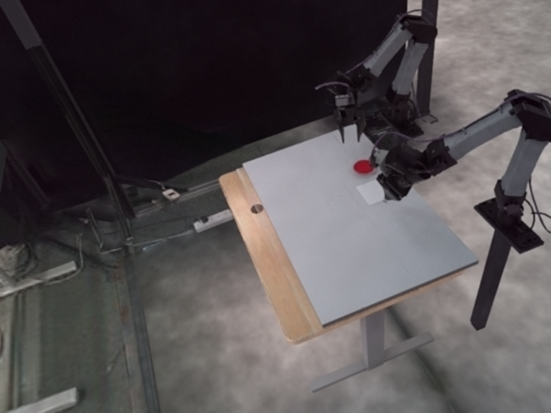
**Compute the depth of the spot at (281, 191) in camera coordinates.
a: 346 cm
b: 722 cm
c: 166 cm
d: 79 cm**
c

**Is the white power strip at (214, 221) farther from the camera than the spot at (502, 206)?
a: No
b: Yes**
b

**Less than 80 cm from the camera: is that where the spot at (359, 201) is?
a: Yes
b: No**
b

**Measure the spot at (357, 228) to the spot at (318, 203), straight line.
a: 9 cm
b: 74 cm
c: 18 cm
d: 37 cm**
c

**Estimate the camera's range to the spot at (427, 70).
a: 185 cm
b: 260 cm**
b

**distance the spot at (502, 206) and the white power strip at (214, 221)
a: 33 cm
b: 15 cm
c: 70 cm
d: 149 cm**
d

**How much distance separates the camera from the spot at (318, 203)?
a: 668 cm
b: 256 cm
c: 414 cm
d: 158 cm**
d

